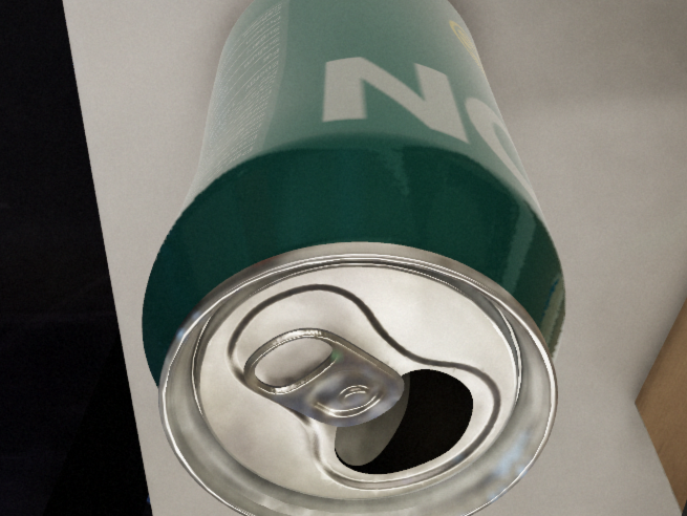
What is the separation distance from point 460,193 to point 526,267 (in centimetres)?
1.3

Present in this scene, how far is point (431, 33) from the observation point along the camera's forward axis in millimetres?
154

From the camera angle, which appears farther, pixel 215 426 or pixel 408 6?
pixel 408 6

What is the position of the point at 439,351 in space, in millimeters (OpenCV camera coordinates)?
(13, 13, 109)

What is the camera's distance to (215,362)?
110mm

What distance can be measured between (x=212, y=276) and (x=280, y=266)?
12 mm

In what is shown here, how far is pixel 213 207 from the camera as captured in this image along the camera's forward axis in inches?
4.23

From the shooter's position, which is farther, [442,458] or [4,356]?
[4,356]

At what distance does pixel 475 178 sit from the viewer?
0.107m

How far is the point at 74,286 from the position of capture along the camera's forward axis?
1.176m

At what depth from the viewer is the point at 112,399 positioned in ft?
2.317

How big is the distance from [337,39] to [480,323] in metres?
0.064

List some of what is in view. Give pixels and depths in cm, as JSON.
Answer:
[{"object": "green soda can", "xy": [362, 238], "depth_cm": 9.8}]

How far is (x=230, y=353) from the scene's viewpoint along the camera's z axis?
0.359 feet

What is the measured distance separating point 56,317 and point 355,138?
1189 mm

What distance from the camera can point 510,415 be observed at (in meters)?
0.115

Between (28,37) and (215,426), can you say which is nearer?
(215,426)

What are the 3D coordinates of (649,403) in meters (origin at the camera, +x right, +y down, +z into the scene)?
(0.100, 0.047, 0.265)
